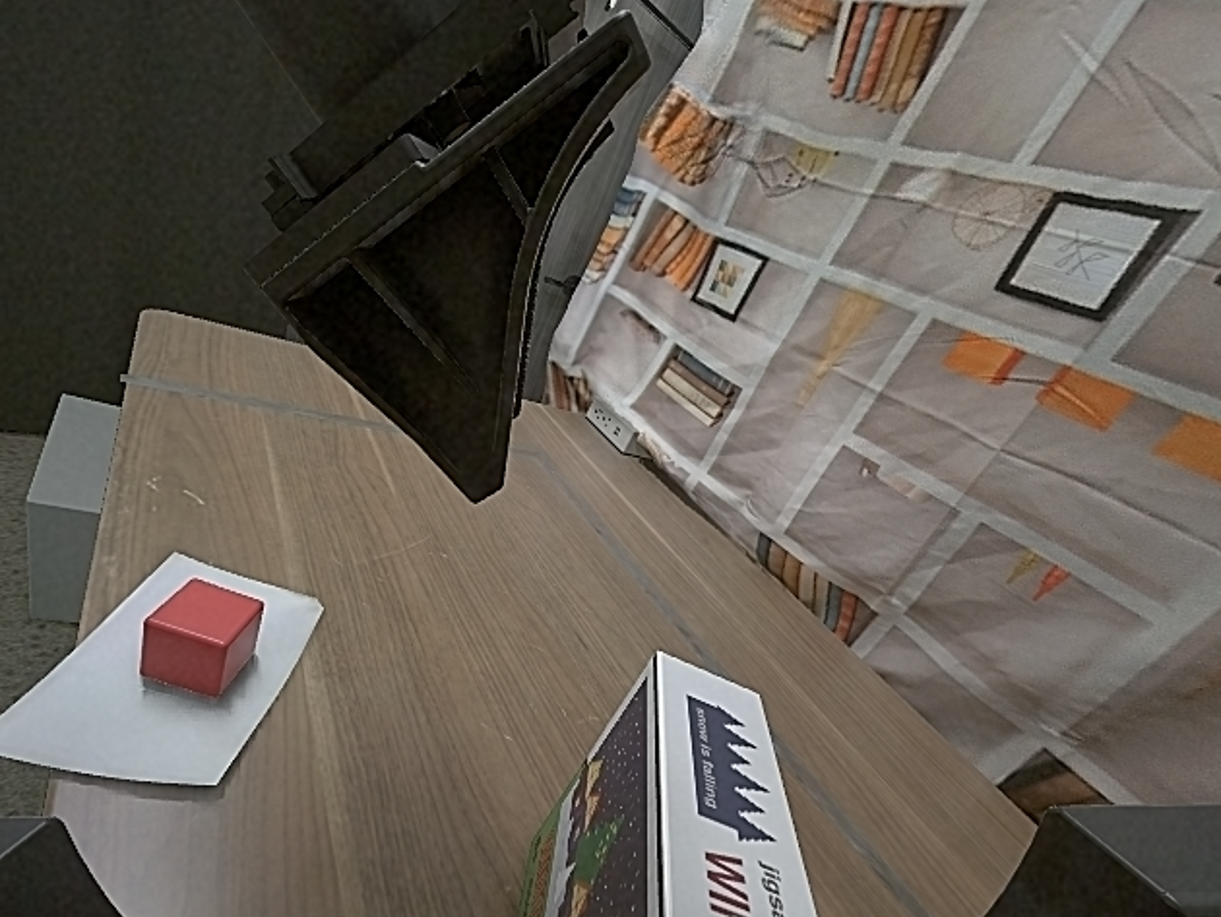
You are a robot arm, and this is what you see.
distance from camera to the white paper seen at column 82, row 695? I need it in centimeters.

28.2cm.

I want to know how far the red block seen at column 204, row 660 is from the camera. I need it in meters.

0.293m.

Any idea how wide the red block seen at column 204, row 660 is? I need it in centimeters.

6.1cm.

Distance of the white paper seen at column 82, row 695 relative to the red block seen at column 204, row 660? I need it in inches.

2.3in.

